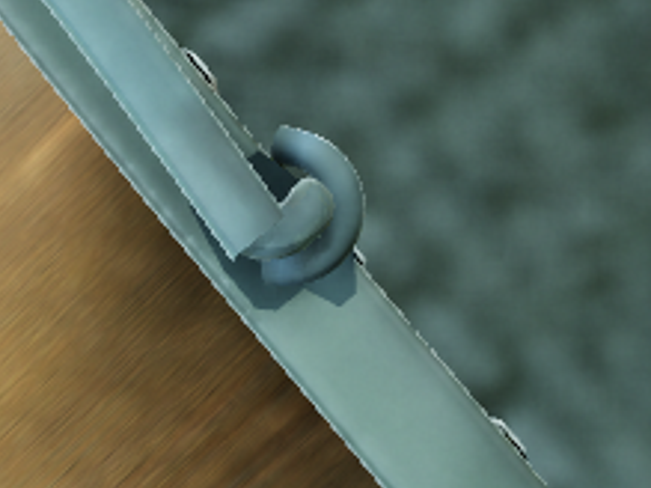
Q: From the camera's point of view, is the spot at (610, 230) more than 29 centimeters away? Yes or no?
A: yes
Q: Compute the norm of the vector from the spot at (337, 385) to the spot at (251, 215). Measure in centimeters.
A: 2.7 centimeters
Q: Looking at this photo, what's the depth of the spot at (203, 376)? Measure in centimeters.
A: 49.9 centimeters
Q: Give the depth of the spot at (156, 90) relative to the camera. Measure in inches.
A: 8.8 inches
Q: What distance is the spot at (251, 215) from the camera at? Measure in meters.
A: 0.223 meters
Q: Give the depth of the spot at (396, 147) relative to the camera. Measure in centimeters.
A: 48.5 centimeters
